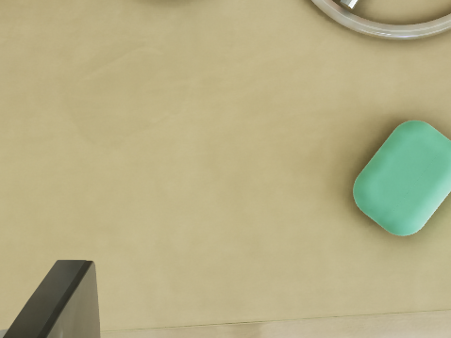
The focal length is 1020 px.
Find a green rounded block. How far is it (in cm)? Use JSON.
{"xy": [405, 169], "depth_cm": 54.7}
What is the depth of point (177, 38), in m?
0.583
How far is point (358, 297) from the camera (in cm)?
56.2
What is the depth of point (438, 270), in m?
0.562
